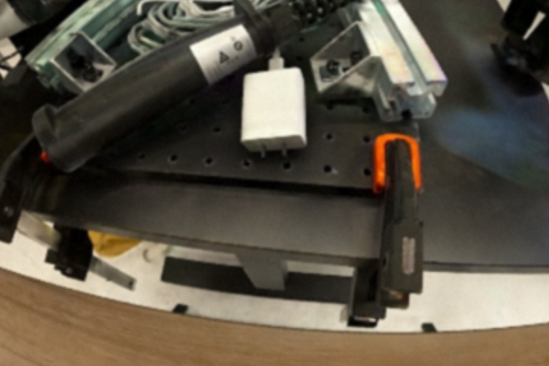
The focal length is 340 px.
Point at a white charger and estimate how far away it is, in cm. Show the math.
Location: (265, 99)
Edge pixels: (243, 104), (305, 104)
Size in pixels = 305 − 243 = 62 px
Real size ≈ 3.8 cm
Distance from the camera = focal length × real size / size in pixels = 340 × 3.8 / 62 = 20.8 cm
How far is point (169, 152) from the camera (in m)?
0.221
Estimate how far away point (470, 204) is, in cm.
20.6
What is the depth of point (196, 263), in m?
0.837
